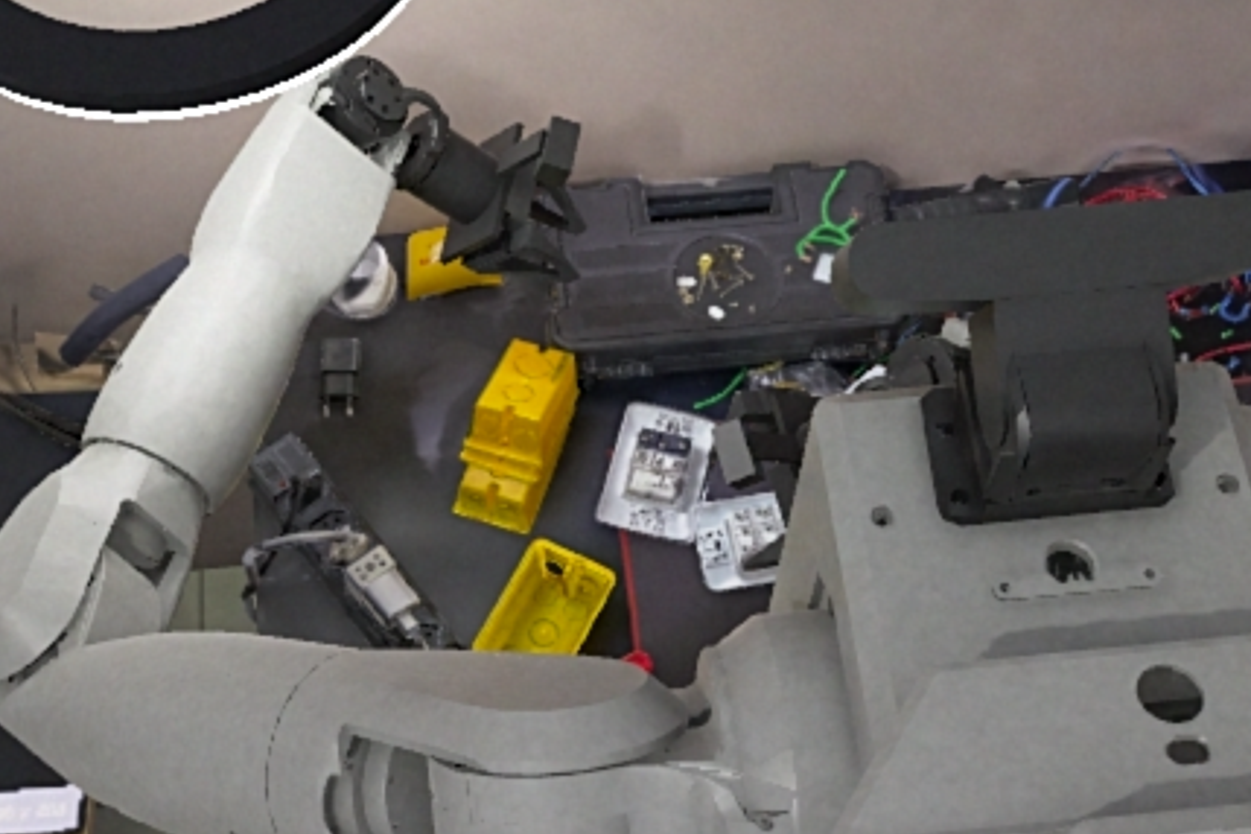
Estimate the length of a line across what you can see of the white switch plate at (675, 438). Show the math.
Physical size ≈ 8.7 cm
Opposite edges: (609, 459), (708, 484)
Size in the image = √((708 - 609)² + (484 - 459)²) = 102 px
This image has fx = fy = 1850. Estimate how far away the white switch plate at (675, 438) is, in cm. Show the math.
Distance from the camera = focal length · physical size / size in the image = 1850 · 8.7 / 102 = 157.8 cm
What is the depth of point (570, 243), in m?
1.62
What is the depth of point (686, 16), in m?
1.48
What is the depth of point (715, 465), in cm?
158.1
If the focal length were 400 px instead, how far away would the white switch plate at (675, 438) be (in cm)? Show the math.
Distance from the camera = focal length · physical size / size in the image = 400 · 8.7 / 102 = 34.1 cm
